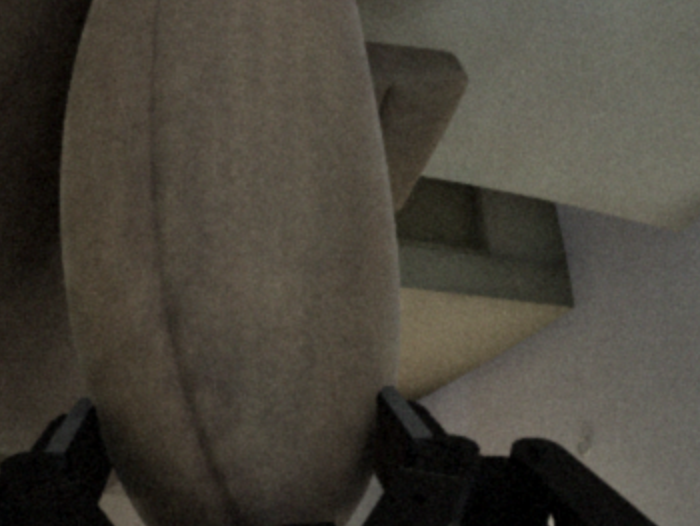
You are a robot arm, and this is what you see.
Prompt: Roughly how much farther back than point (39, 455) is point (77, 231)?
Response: about 3.9cm

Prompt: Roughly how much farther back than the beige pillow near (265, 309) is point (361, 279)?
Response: about 2.9cm

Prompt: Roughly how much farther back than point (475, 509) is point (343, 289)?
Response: about 3.0cm

